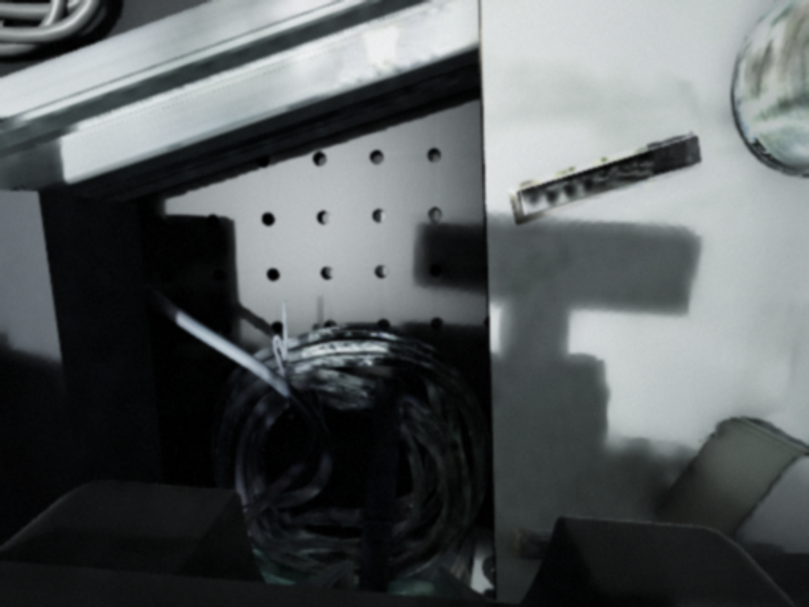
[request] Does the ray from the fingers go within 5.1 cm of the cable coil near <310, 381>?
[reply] no
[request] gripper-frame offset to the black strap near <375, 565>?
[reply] left: 1.0 cm, then down: 2.1 cm, then forward: 2.2 cm
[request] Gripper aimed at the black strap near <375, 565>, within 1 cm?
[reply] no
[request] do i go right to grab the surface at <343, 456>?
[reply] no
